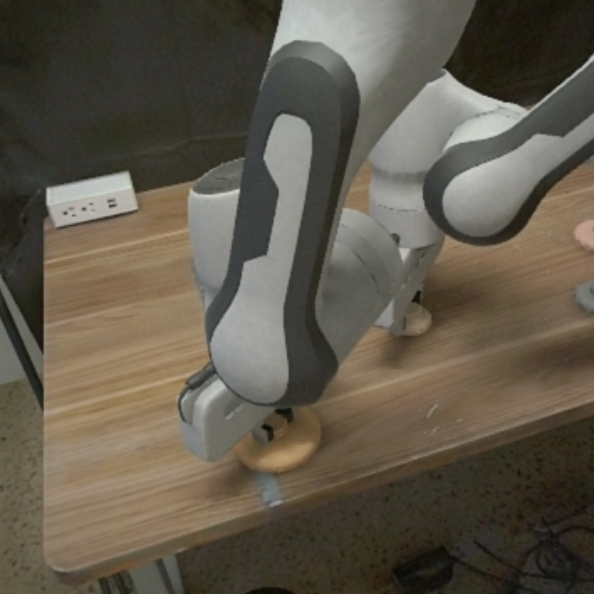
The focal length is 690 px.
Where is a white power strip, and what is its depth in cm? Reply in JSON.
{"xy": [121, 197], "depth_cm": 114.5}
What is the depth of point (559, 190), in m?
1.106
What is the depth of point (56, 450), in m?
0.748
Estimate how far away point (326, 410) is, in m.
0.762
